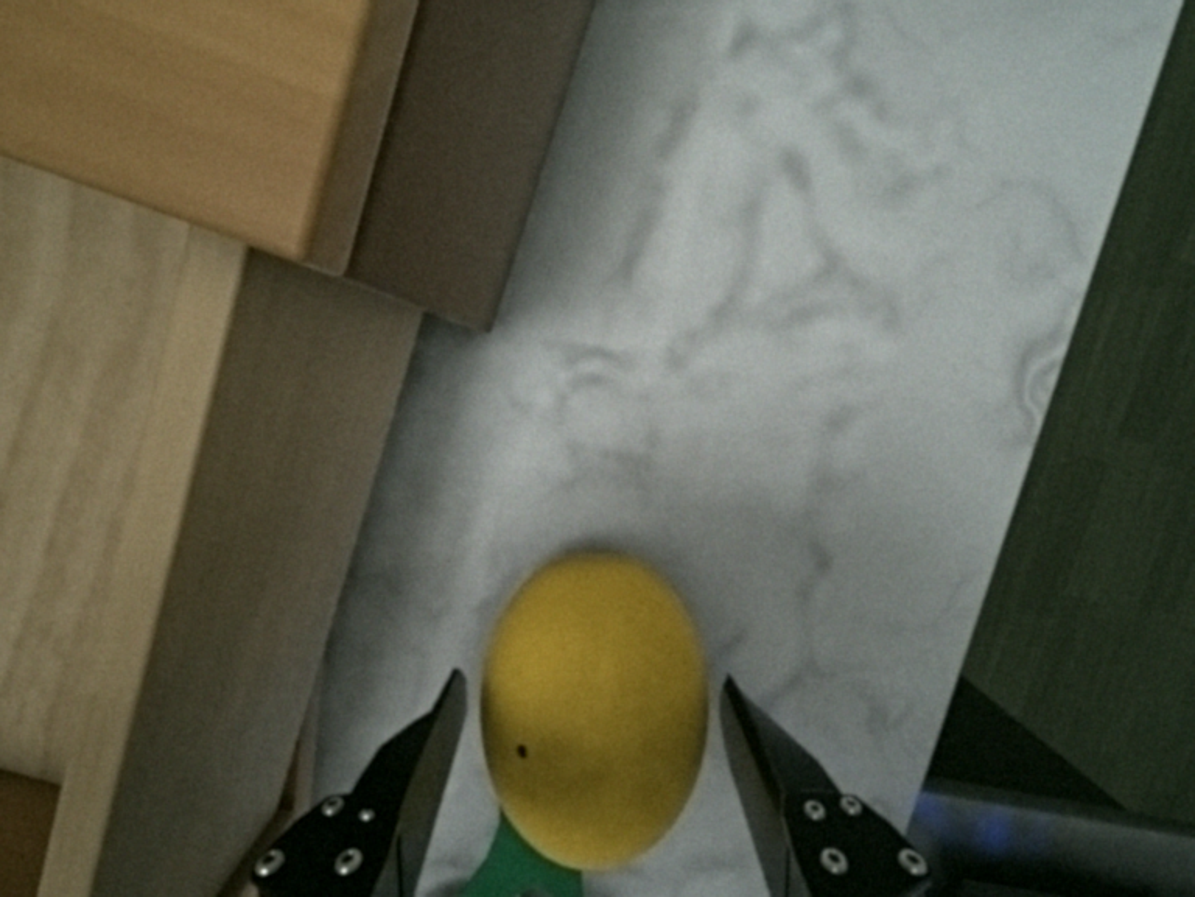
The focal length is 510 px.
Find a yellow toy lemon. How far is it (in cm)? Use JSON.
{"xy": [610, 784], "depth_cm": 14.6}
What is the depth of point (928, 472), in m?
0.202
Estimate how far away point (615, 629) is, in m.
0.155
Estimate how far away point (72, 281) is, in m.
0.155
